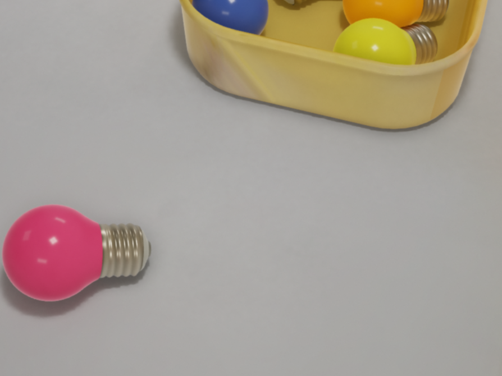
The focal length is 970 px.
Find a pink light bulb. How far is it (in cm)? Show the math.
Location: (65, 255)
Opposite edges: (4, 268), (135, 225)
Size in the image = √((135 - 4)² + (268 - 225)²) = 138 px
Physical size ≈ 6.1 cm
Distance = focal length × physical size / size in the image = 970 × 6.1 / 138 = 42.9 cm
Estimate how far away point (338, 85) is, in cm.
50.1
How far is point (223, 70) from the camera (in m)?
0.520
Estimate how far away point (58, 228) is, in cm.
42.4
